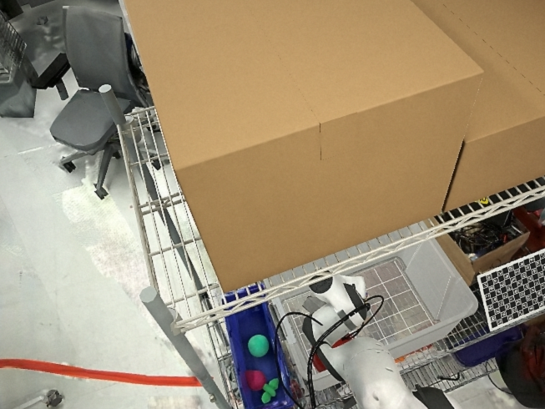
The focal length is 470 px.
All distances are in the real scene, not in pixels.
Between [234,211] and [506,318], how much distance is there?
1.250 metres

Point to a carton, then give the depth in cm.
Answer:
(325, 135), 56.6 cm

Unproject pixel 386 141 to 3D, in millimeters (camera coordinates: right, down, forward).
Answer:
(150, -83, 616)

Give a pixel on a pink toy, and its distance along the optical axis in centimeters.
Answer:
[254, 382], 144.1 centimeters

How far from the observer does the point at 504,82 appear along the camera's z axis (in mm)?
749

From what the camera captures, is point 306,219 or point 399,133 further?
point 306,219

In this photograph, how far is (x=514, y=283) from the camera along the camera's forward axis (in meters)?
1.494

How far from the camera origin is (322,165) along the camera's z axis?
1.999 ft

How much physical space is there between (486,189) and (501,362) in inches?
49.20

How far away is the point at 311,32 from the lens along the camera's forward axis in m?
0.660

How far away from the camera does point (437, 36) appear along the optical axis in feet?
2.056

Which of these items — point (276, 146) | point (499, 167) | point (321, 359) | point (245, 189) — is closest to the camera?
point (276, 146)

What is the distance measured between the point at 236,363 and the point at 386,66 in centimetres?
105.6

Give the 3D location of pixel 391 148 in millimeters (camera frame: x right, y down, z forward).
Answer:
(160, -76, 630)

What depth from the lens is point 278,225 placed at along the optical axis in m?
0.679

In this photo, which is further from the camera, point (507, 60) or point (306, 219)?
point (507, 60)

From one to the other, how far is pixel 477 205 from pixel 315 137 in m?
1.110

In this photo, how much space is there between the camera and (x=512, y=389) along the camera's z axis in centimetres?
186.0

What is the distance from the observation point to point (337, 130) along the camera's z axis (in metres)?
0.567
